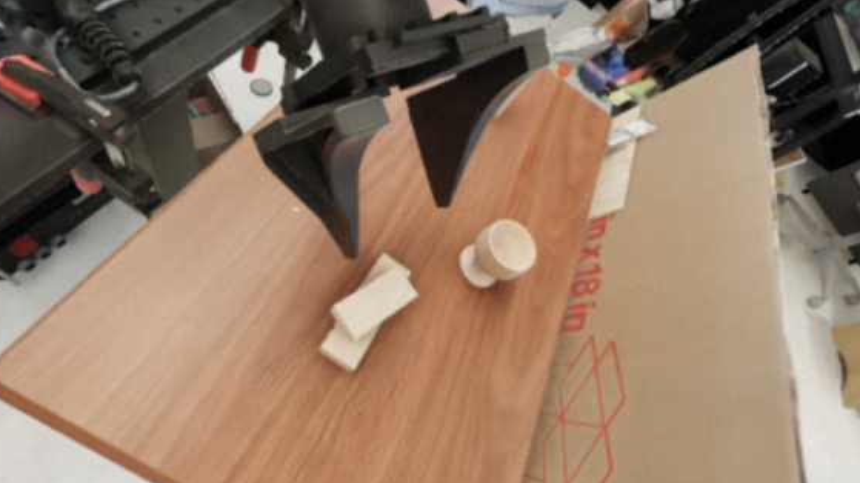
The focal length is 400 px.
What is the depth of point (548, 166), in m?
0.48
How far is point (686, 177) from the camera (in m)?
0.42
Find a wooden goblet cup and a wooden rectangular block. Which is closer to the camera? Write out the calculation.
Wooden goblet cup: at (508, 237), depth ≈ 35.4 cm
Wooden rectangular block: at (363, 316), depth ≈ 28.7 cm
Compare the depths: 28.7 < 35.4
Closer to the camera: wooden rectangular block
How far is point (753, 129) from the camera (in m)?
0.39
